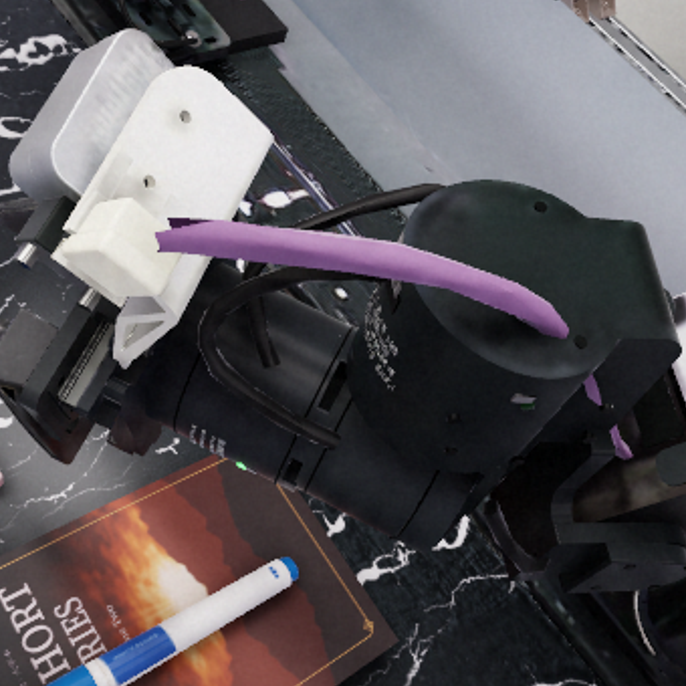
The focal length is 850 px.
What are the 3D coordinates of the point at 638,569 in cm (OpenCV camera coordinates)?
(9.1, 7.0, 26.5)

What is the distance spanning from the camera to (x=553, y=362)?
0.629ft

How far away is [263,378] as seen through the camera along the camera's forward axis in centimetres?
25.3

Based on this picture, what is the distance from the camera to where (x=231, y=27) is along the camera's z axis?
69.9 centimetres

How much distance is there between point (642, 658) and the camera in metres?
0.49

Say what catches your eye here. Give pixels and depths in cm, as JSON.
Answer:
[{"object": "large white marker", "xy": [152, 642], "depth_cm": 38.2}]

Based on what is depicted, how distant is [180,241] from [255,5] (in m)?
0.62

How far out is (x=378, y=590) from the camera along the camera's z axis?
0.48 metres

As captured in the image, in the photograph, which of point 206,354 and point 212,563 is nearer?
point 206,354

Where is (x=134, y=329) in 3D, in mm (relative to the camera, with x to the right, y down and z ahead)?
(-56, -3, 226)

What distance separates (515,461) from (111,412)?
0.366ft

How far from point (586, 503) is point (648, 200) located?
1.872 feet

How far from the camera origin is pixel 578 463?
243 millimetres

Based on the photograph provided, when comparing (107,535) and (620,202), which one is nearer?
(107,535)

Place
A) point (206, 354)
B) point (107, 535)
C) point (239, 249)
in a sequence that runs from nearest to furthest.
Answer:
point (239, 249) < point (206, 354) < point (107, 535)

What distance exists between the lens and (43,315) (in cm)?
50.7

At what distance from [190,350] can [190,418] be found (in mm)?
23

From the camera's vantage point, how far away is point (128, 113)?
19.2cm
